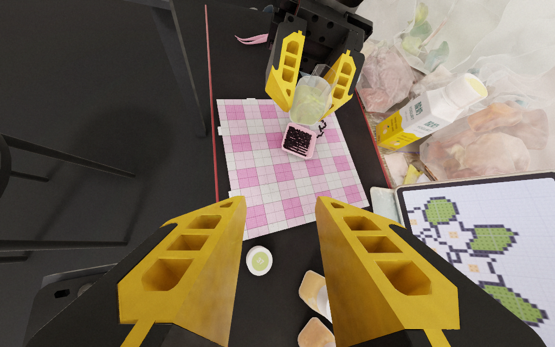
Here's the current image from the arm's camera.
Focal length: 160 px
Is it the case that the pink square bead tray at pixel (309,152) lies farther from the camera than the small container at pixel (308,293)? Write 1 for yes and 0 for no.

1

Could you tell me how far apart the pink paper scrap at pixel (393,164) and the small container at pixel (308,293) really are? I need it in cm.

approximately 28.2cm

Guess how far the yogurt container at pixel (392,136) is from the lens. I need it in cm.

approximately 29.1cm

